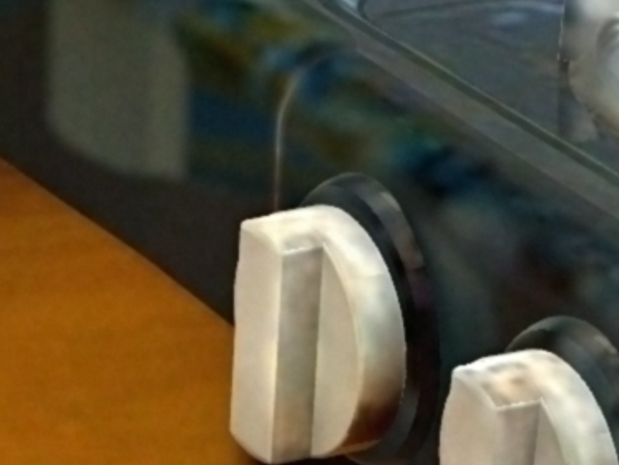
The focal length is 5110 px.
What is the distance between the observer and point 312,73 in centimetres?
62.2

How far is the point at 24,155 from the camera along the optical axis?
697 mm

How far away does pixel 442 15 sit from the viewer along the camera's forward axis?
0.64m

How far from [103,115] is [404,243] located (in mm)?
89

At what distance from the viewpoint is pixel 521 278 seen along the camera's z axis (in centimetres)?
57.6

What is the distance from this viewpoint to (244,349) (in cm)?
60.5

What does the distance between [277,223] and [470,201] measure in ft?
0.08

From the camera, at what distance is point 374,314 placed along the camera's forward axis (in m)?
0.59

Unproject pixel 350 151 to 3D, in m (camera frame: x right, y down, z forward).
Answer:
(0.005, -0.010, 0.610)

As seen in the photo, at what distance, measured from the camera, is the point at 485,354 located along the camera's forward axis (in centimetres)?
58.5

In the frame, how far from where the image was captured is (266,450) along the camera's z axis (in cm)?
60.4

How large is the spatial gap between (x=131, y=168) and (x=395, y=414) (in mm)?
84

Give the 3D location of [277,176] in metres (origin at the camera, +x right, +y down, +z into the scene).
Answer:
(-0.004, -0.007, 0.627)

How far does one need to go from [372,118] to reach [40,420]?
5.6 cm

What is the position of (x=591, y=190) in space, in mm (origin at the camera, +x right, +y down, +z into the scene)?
(32, -5, 581)

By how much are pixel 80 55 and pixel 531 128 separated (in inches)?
3.83

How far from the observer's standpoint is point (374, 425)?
1.966ft
